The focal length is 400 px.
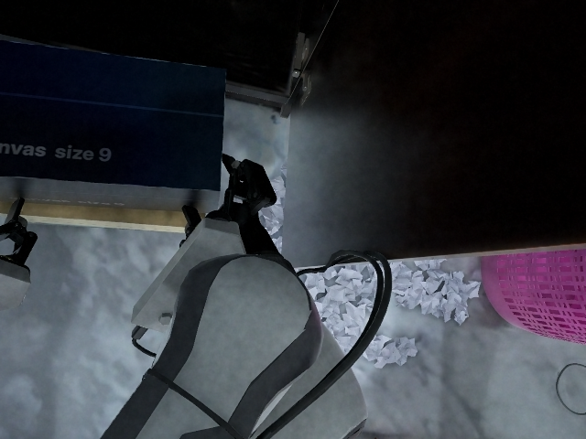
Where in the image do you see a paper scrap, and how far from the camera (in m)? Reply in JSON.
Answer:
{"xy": [355, 313], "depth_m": 0.829}

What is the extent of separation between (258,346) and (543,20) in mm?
213

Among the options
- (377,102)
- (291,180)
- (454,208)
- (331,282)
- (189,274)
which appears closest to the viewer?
(454,208)

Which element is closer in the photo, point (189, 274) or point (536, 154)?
point (536, 154)

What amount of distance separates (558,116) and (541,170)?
0.076 ft

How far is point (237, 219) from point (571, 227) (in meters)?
0.341

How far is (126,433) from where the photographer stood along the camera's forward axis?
0.178 meters

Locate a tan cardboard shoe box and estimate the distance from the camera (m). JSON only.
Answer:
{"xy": [137, 226], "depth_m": 0.606}

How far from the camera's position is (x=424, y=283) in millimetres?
863

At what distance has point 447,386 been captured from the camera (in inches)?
33.79

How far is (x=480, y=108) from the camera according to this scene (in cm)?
22.1

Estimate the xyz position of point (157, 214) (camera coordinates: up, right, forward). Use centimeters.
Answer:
(0.7, -19.7, 58.2)

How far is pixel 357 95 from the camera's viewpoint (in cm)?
41.9

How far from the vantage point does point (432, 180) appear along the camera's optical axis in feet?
0.857

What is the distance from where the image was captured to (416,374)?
84.6 cm

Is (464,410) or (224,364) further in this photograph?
(464,410)

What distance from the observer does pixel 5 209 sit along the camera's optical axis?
1.769 feet

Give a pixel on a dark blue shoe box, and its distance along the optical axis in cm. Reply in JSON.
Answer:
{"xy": [25, 187], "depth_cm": 46.6}

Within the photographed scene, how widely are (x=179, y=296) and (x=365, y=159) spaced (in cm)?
22.0

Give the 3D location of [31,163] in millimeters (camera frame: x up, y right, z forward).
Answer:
(61, -283, 434)
